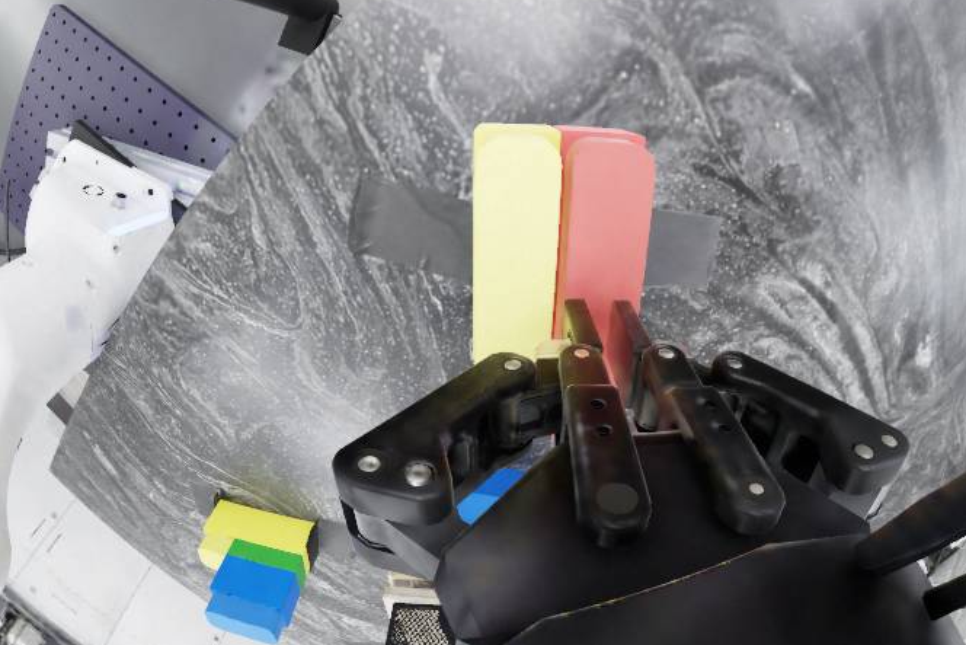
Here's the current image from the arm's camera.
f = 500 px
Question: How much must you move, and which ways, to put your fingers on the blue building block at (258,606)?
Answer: Move 21.2cm to the left, 25.5cm down and 2.2cm forward.

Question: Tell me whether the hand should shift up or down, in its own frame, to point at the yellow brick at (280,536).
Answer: To aim directly at the yellow brick at (280,536), the end effector must shift, in its own frame, down.

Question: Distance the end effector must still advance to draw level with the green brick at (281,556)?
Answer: The green brick at (281,556): 7.4cm.

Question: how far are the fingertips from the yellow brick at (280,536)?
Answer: 34.7cm from the fingertips.

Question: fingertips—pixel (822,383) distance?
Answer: I estimate 27.1cm.

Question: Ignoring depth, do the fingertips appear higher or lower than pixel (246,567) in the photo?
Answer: In the photo, the fingertips appear higher than pixel (246,567).

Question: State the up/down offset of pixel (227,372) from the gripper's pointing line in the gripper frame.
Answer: 10.3cm down.

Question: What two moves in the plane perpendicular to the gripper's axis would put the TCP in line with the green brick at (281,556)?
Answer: 21.0cm to the left and 25.3cm down, roughly.

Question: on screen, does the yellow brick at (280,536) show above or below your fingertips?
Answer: The yellow brick at (280,536) appears below the fingertips in the photo.

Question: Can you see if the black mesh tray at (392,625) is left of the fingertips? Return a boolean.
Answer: true

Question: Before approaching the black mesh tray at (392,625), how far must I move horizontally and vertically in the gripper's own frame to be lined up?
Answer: To center the black mesh tray at (392,625) on the tool axis, the gripper moves 11.2cm to the left and 27.8cm down.

